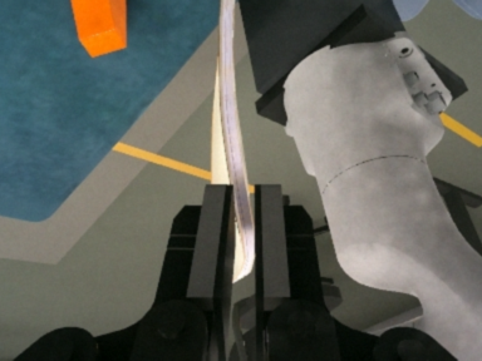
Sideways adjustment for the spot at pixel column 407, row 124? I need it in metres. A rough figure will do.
0.15 m to the right

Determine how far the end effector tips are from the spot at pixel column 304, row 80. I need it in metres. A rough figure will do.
about 0.42 m

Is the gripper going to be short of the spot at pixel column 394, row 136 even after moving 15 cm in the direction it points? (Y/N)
Y

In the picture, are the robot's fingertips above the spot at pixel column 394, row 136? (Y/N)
N

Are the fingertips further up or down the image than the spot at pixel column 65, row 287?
up

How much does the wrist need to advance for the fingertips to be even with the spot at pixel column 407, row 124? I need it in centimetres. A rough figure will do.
about 33 cm

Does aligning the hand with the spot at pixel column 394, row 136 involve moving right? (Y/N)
Y

